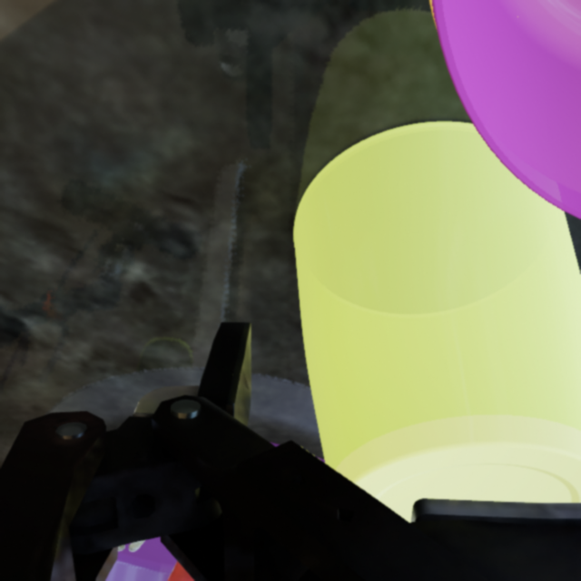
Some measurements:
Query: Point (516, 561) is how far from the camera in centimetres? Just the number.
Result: 8.6
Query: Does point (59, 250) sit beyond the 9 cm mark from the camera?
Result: Yes
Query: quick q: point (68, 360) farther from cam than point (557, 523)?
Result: Yes
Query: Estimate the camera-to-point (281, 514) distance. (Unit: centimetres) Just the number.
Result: 8.3
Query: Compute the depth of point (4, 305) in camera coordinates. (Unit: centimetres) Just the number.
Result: 21.7
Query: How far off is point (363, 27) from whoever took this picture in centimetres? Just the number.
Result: 14.3
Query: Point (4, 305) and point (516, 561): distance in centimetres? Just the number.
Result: 18.3
